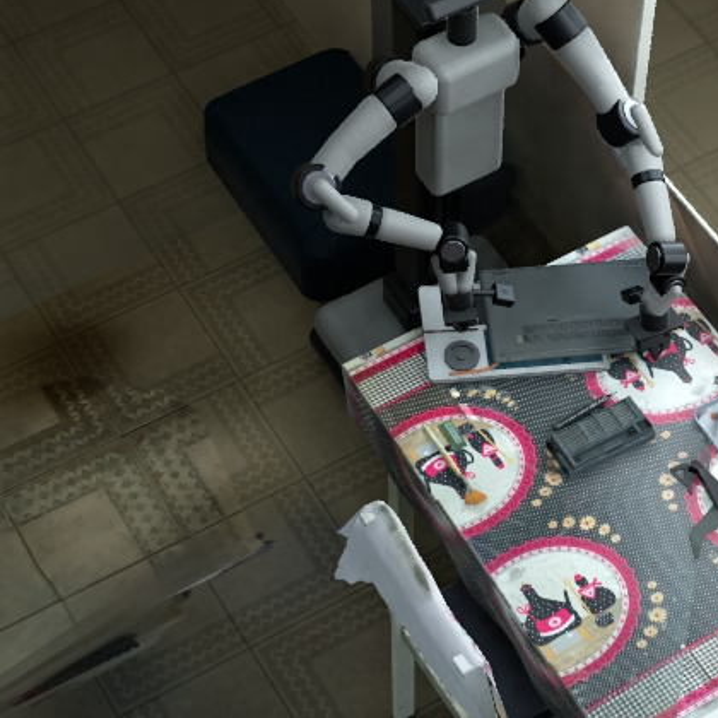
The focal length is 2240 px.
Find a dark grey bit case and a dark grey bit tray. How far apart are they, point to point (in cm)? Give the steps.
Dark grey bit case: at (556, 457), depth ≈ 432.4 cm
Dark grey bit tray: at (602, 436), depth ≈ 430.7 cm
Offset in the image plane ≈ 9.7 cm
Depth offset = 432.4 - 430.7 = 1.7 cm
Total distance = √(offset in the image plane² + depth offset²) = √(9.7² + 1.7²) = 9.8 cm
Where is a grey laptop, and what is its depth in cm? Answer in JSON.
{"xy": [460, 354], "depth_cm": 444.9}
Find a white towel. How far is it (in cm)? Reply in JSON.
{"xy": [400, 583], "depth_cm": 404.8}
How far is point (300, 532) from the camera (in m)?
5.08
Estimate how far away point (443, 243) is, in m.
4.24
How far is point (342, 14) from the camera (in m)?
5.71
